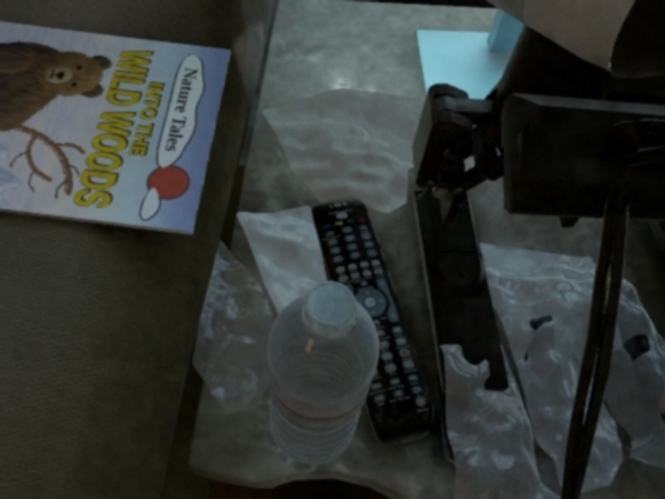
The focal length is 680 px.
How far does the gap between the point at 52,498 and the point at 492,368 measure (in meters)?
0.310

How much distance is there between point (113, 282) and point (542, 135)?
27.2 centimetres

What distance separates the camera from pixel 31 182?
0.420 meters

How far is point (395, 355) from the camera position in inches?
20.07

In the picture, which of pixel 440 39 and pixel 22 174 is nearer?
pixel 22 174

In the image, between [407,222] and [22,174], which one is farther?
[407,222]

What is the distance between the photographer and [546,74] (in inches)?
11.91

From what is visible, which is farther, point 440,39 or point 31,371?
point 440,39

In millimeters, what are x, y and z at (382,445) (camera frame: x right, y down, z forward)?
(36, 143, 496)

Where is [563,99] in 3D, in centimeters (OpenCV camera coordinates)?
(8.7, -5.7, 25.8)

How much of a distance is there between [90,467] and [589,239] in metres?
0.453

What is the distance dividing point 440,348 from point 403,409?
0.057 m

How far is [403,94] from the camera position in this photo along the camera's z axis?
687 millimetres

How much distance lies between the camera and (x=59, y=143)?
43.5 cm

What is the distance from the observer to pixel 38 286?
1.291 ft

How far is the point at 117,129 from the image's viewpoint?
444mm

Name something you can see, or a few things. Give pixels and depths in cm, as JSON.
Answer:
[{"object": "white wrapper", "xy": [285, 260], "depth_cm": 55.0}, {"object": "picture book", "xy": [146, 96], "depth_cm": 45.9}, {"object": "clear plastic water bottle", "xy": [337, 383], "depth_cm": 35.5}, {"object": "dark flat bar", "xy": [450, 276], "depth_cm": 54.3}, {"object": "translucent sheet", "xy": [365, 148], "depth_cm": 61.8}]

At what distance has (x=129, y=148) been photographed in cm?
43.8
